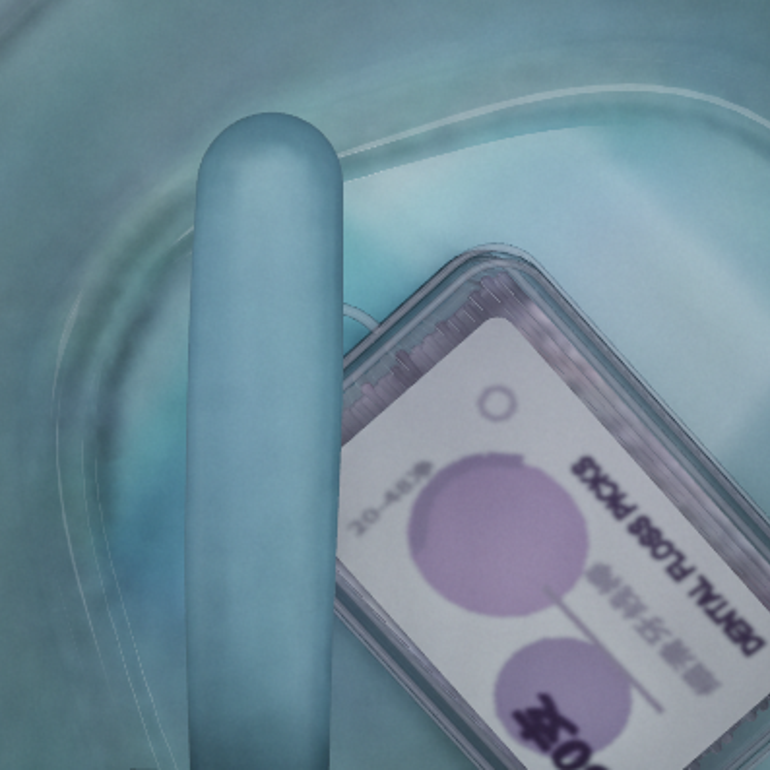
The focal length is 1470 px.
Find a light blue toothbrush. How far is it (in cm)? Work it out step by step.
Pixel: (284, 452)
Edges: (186, 440), (340, 443)
Span in pixels = sqrt((340 - 186)^2 + (443 - 440)^2) = 154 px
True span ≈ 1.6 cm
Depth = focal length * true span / span in pixels = 1470 * 1.6 / 154 = 15.3 cm
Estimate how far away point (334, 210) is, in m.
0.15
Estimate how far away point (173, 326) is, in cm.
26.3
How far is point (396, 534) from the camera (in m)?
0.24
